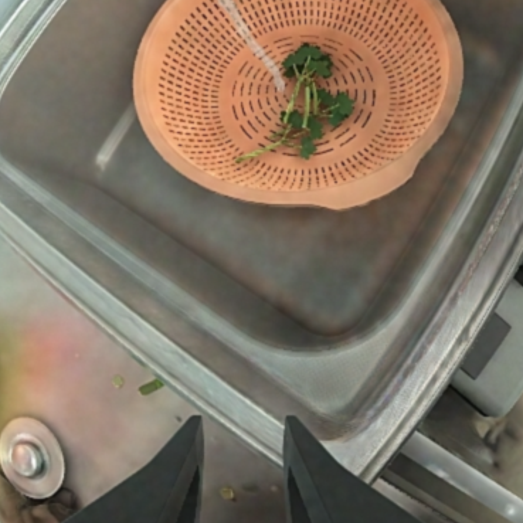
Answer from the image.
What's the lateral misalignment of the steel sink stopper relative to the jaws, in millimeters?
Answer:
Best guess: 201 mm to the left.
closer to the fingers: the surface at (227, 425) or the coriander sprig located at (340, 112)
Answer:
The surface at (227, 425) sits closer.
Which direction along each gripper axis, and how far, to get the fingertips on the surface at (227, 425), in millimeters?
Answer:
You'd move 8 mm to the left, 60 mm down and 69 mm forward.
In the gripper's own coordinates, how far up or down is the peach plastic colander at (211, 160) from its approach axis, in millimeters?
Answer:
Shift 51 mm up.
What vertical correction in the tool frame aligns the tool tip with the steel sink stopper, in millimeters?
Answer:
Just 219 mm down.
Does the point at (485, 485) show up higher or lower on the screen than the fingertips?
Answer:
The point at (485, 485) is lower in the camera image.
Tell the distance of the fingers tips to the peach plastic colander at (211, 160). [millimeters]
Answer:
304 mm in a straight line.
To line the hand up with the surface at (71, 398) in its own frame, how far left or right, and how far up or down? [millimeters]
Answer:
To center the surface at (71, 398) on the tool axis, the gripper moves 163 mm to the left and 150 mm down.
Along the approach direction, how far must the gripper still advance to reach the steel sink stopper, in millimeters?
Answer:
I'd say 165 mm.
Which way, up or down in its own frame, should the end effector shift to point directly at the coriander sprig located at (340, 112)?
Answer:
You'd move up.
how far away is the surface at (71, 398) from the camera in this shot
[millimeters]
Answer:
Maybe 358 mm.
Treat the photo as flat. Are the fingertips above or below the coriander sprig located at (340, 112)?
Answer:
The fingertips appear below the coriander sprig located at (340, 112) in the photo.
